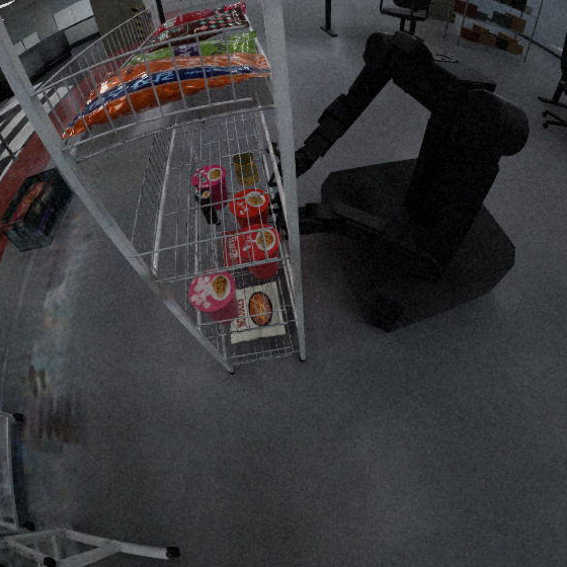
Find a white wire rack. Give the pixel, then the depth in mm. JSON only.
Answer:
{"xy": [19, 80], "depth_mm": 157}

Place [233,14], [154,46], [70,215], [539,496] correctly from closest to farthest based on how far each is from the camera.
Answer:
[154,46] < [233,14] < [539,496] < [70,215]

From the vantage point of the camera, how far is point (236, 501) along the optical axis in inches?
30.65

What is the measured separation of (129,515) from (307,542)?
0.614m

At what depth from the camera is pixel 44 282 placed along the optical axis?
1.274m

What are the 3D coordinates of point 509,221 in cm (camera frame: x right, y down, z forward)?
(118.2, -32.7, 125.4)

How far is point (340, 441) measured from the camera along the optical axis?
0.858m

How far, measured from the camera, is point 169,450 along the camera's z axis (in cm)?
87.2

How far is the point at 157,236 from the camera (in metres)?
0.550

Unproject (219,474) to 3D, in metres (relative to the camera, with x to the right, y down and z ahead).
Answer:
(-0.212, 0.612, 0.827)

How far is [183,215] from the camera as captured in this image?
139.8 centimetres

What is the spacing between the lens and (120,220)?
1.432 m

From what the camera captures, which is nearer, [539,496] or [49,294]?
[539,496]

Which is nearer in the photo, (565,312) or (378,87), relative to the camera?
(378,87)

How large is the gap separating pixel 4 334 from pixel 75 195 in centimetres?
98.0

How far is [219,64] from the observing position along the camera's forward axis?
0.275 metres

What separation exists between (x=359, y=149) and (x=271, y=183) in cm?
100.8

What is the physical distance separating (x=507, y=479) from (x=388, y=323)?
753 millimetres
